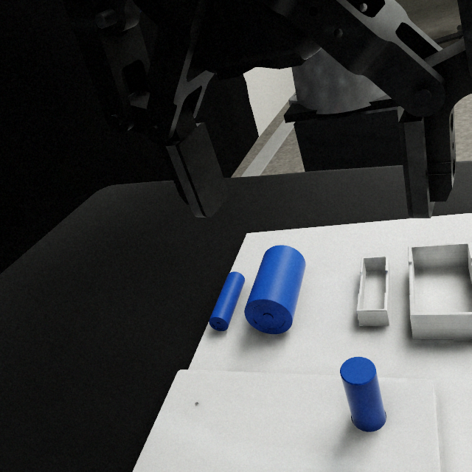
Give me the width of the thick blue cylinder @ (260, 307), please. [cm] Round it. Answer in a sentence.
The thick blue cylinder @ (260, 307) is approximately 3 centimetres in width.
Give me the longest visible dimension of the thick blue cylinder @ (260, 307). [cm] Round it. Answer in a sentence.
At full length, the thick blue cylinder @ (260, 307) measures close to 7 centimetres.
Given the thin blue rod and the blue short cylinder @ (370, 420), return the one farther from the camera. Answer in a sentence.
Between the thin blue rod and the blue short cylinder @ (370, 420), the one lying at greater depth is the thin blue rod.
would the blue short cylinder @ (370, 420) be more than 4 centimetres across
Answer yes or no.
no
